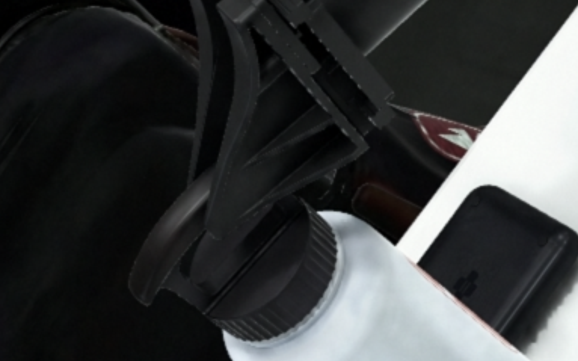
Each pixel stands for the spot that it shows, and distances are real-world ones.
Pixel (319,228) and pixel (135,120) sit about 0.34m from each other.
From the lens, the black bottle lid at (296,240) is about 1.80m away.
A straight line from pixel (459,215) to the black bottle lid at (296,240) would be 0.28m long.
